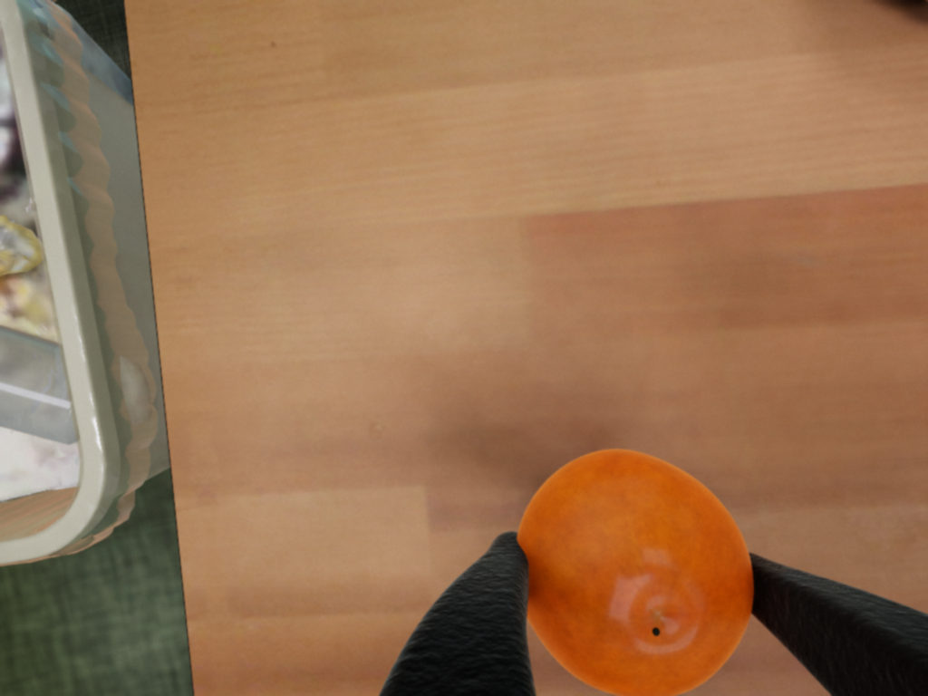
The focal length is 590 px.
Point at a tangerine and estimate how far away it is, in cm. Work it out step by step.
Position in the image: (667, 591)
Edge pixels: (529, 586), (750, 558)
Span in pixels = √((750 − 529)² + (586 − 558)²) = 223 px
Actual span ≈ 4.8 cm
Depth = focal length × actual span / span in pixels = 590 × 4.8 / 223 = 12.7 cm
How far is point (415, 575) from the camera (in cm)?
20.4
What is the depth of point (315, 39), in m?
0.203
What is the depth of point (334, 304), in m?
0.204
